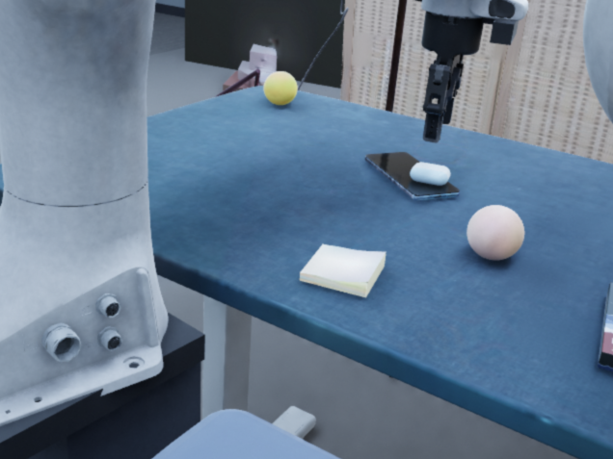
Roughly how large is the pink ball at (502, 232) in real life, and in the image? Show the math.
Physical span ≈ 6.3 cm
Edges: (466, 232), (524, 232)
Span in the image = 524 - 466 = 58 px
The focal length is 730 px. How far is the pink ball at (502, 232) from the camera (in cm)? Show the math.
Distance from the camera = focal length × physical span / span in the image = 730 × 6.3 / 58 = 79.3 cm
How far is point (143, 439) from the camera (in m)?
0.64
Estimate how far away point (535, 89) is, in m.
1.78
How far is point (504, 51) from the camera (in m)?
1.81
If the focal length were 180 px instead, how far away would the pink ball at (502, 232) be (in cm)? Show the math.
Distance from the camera = focal length × physical span / span in the image = 180 × 6.3 / 58 = 19.6 cm
